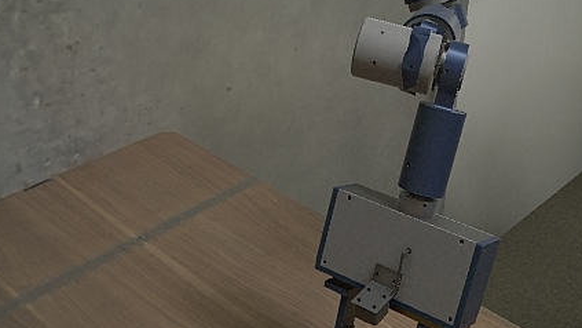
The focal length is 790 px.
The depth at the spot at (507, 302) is 7.4 feet.
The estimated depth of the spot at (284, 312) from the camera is 3.1 feet.
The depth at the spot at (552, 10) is 7.2 feet.
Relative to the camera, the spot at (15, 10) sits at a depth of 3.6 feet.
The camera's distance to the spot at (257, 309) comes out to 3.2 feet.
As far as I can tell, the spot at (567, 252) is 8.0 feet from the camera.
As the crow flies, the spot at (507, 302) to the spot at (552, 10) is 2.8 feet.
